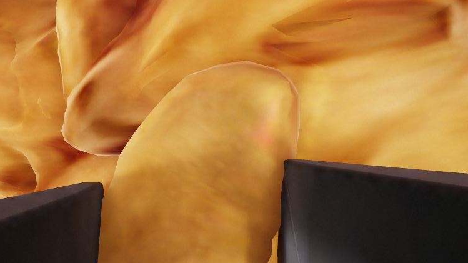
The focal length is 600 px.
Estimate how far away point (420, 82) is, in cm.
10.1
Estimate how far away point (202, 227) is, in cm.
6.2
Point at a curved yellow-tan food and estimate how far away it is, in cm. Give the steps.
Pixel: (230, 179)
Endpoints: (116, 165), (282, 177)
Span in pixels = sqrt((282 - 116)^2 + (177 - 165)^2) = 166 px
Real span: about 1.9 cm
Distance = focal length * real span / span in pixels = 600 * 1.9 / 166 = 6.9 cm
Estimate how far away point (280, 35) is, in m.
0.093
